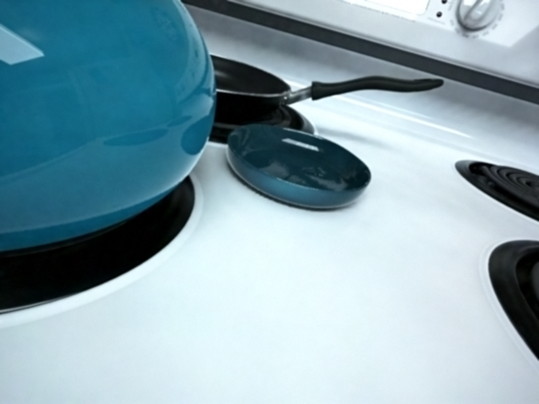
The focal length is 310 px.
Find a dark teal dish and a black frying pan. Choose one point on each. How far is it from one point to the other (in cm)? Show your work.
Dark teal dish: at (315, 182), depth ≈ 26.8 cm
Black frying pan: at (252, 92), depth ≈ 43.0 cm
Offset in the image plane ≈ 14.8 cm
Depth offset = 43.0 - 26.8 = 16.2 cm
Distance = sqrt(offset in the image plane^2 + depth offset^2) = sqrt(14.8^2 + 16.2^2) = 21.9 cm
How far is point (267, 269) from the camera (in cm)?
17.0
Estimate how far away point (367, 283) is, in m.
0.179
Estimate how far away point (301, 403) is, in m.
0.115
